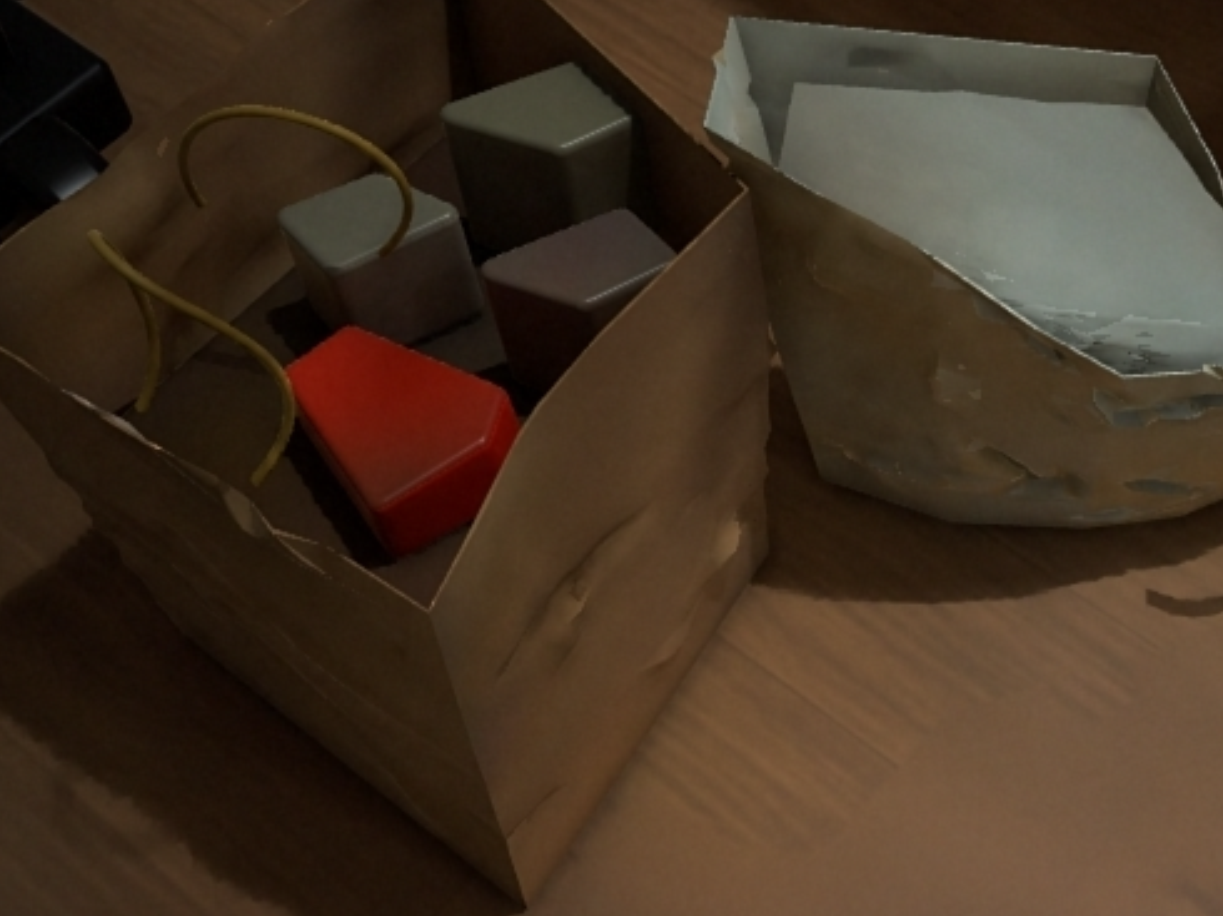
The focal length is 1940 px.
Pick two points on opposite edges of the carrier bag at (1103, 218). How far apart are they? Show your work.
Real span ≈ 26.7 cm
Edges: (1075, 526), (1119, 52)
Span in pixels = √((1119 - 1075)² + (526 - 52)²) = 476 px
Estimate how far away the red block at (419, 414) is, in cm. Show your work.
Real span ≈ 8.2 cm
Edges: (333, 473), (476, 376)
Span in pixels = √((476 - 333)² + (473 - 376)²) = 173 px
Distance = focal length · real span / span in pixels = 1940 · 8.2 / 173 = 92.0 cm
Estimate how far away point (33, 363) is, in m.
0.930
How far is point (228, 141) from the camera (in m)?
0.952
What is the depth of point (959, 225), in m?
0.933
